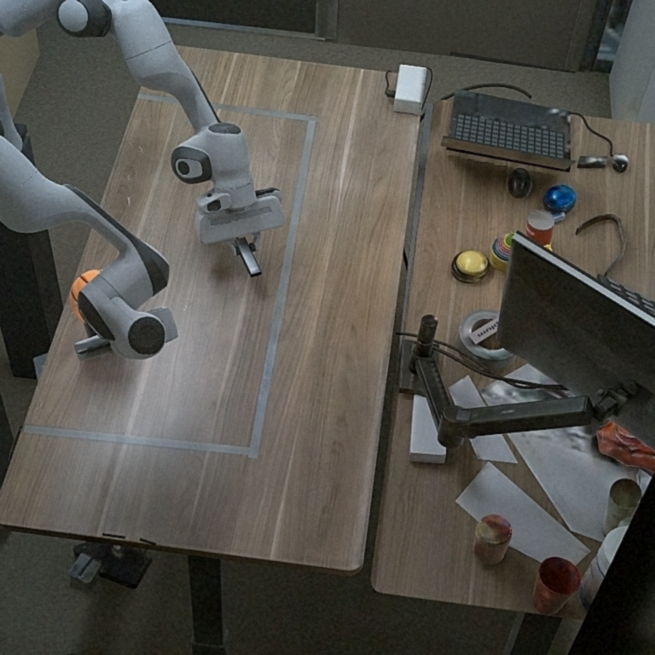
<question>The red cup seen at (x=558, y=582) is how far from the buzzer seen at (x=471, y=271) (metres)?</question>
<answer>Roughly 0.81 m.</answer>
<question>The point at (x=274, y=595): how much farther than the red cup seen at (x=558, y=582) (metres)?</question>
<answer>The point at (x=274, y=595) is farther by 0.88 m.</answer>
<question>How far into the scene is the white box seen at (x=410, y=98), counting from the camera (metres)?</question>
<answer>Around 3.22 m.</answer>
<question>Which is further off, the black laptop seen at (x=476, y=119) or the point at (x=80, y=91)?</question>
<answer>The point at (x=80, y=91) is farther.</answer>
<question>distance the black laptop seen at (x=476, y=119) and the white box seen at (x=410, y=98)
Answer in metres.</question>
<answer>Around 0.20 m, point to point.</answer>
